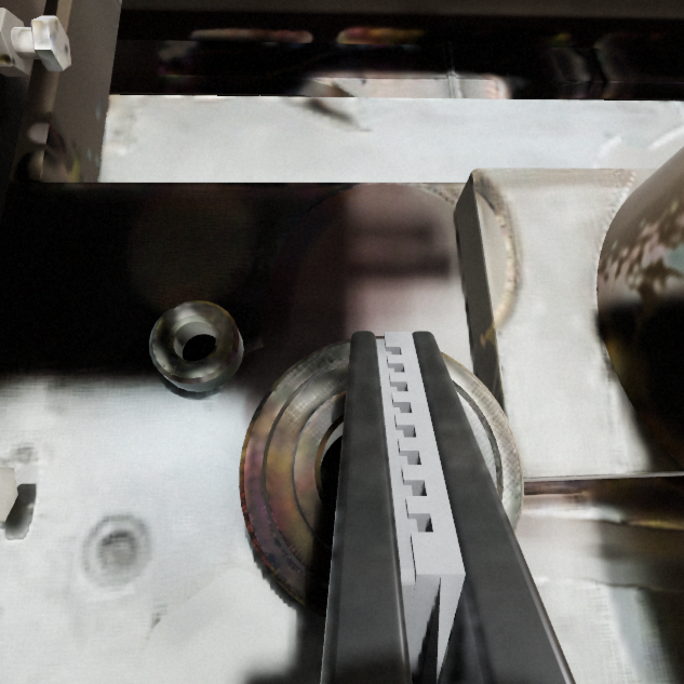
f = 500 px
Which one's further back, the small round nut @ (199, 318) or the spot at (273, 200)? spot at (273, 200)
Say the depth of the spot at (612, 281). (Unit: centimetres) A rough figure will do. 10
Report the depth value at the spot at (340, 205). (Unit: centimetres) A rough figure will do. 13
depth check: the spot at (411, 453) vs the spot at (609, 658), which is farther spot at (609, 658)
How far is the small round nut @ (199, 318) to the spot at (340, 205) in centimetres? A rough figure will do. 5
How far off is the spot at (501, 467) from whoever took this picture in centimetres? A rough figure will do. 9
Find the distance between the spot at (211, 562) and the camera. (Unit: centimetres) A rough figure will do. 10
